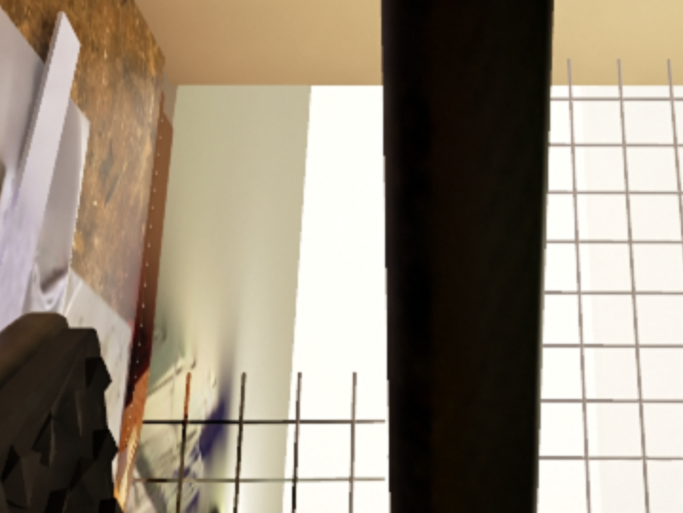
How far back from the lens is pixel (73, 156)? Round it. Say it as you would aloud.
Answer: sixty-three centimetres
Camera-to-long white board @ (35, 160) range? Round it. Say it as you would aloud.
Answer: fifty-seven centimetres
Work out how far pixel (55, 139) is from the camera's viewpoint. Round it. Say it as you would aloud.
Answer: sixty centimetres
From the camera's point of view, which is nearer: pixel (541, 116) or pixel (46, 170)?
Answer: pixel (541, 116)
